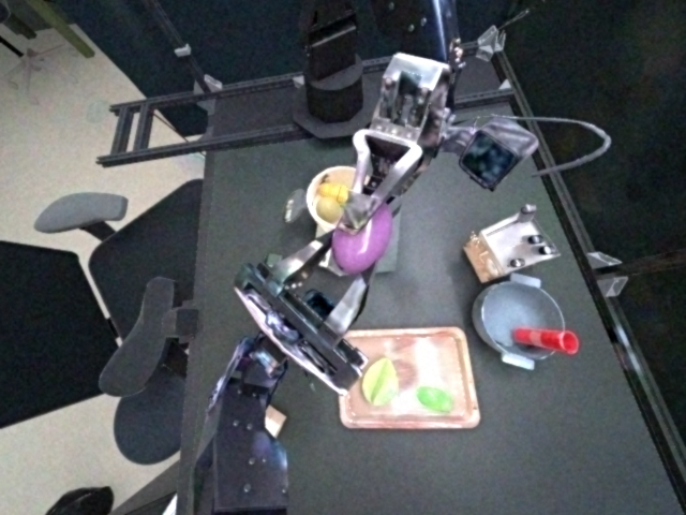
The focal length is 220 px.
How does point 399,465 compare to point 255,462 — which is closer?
point 255,462

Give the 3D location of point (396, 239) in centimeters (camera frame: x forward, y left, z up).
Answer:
(40.5, -10.0, 3.3)

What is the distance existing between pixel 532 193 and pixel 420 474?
1.808 ft

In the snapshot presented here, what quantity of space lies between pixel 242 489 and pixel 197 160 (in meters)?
1.328

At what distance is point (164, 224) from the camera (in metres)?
0.748

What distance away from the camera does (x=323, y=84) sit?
0.429 m

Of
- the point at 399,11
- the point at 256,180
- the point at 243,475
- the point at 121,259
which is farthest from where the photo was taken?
the point at 121,259

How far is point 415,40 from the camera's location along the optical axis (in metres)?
0.220

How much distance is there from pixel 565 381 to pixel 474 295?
0.605 feet

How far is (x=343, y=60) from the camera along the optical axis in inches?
16.64

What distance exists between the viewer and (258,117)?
56.2cm

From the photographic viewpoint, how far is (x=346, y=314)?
17.3cm

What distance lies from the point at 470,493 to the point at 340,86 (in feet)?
2.382

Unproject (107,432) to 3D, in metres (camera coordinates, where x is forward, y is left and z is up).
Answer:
(1.083, 1.184, -0.882)

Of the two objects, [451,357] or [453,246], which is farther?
[453,246]

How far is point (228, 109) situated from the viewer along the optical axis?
57.8cm

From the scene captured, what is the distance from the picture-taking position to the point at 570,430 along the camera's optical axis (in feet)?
1.096
